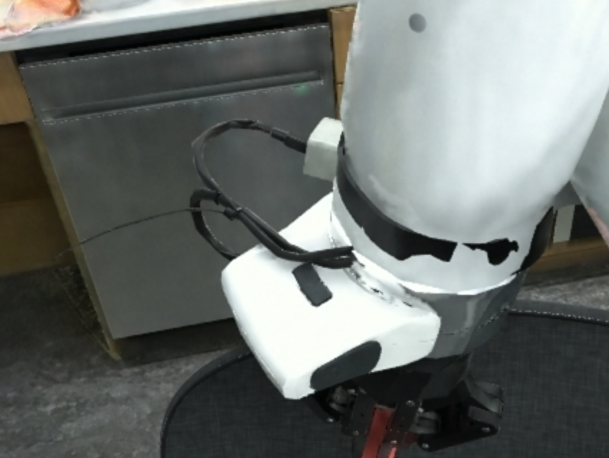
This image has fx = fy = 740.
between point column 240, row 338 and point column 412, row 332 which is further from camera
point column 240, row 338

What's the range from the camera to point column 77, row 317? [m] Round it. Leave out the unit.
2.1

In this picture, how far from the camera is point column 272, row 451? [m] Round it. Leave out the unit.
0.6

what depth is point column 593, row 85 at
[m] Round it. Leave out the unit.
0.2

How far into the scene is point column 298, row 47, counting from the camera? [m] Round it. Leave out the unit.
1.5

